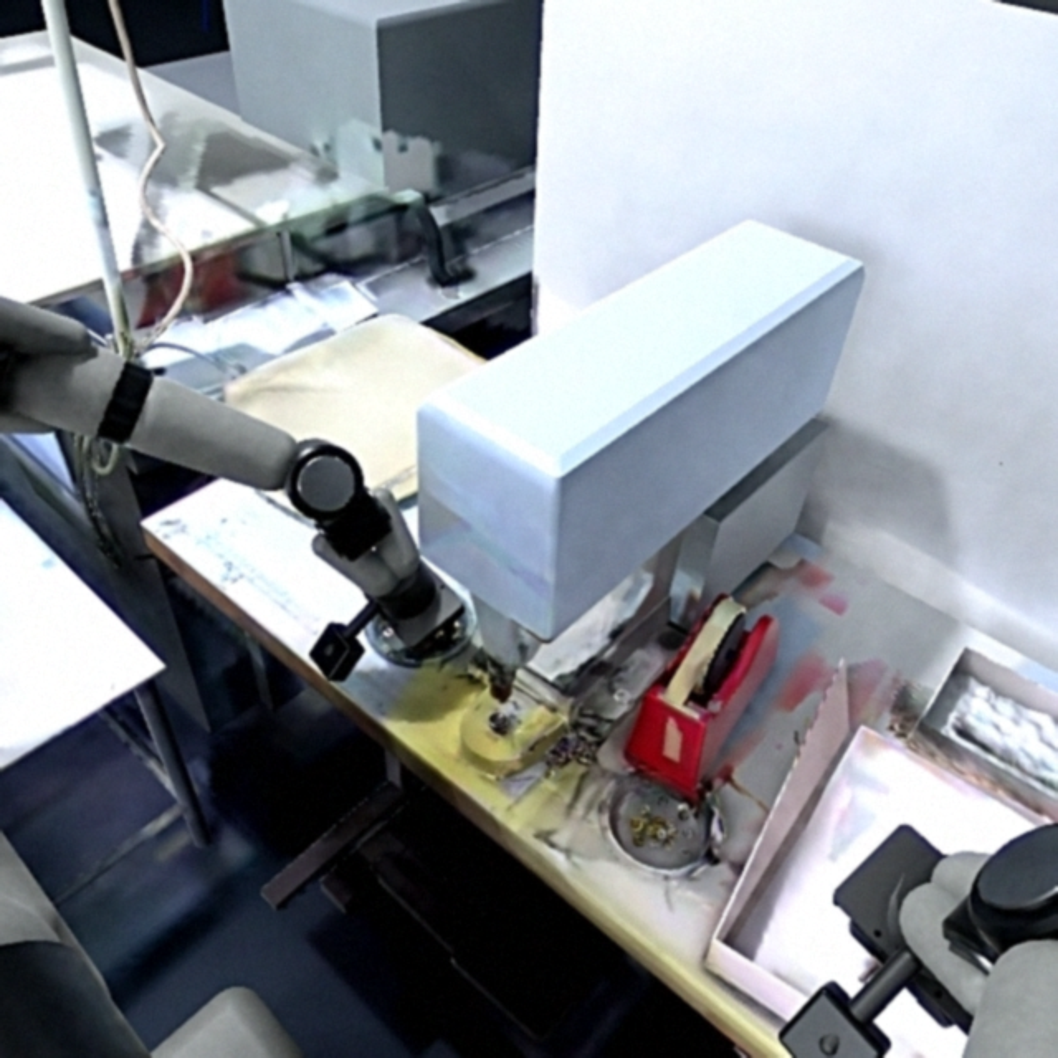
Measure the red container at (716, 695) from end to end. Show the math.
True size ≈ 16.2 cm
Opposite edges: (654, 766), (745, 620)
Size in the image = √((745 - 654)² + (766 - 620)²) = 172 px
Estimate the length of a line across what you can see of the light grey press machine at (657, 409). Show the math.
True size ≈ 44.3 cm
Opposite edges: (474, 613), (809, 241)
Size in the image = √((809 - 474)² + (613 - 241)²) = 501 px
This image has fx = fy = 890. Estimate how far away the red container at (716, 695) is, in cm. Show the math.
Depth = focal length × true size / size in the image = 890 × 16.2 / 172 = 83.8 cm
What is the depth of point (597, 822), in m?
0.792
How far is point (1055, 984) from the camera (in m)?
0.306
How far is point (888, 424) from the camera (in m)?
0.941
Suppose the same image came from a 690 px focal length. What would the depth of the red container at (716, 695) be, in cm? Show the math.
Depth = focal length × true size / size in the image = 690 × 16.2 / 172 = 65.0 cm
